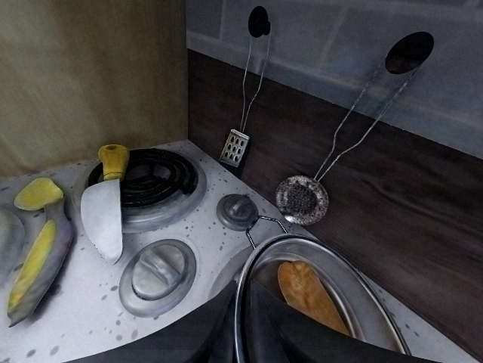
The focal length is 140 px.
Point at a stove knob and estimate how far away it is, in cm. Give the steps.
Position in the image: (155, 262)
Endpoints: (138, 259), (179, 284)
Span in the image = √((179 − 138)² + (284 − 259)²) = 48 px
Actual span ≈ 3.6 cm
Depth = focal length × actual span ÷ span in the image = 140 × 3.6 ÷ 48 = 10.5 cm
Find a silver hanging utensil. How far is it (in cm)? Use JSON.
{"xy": [238, 134], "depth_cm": 17.7}
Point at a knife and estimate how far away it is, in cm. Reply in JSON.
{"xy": [102, 200], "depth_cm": 12.4}
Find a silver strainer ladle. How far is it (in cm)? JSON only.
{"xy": [308, 216], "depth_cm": 15.1}
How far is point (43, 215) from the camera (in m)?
0.126
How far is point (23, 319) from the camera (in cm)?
8.0
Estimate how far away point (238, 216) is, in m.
0.160
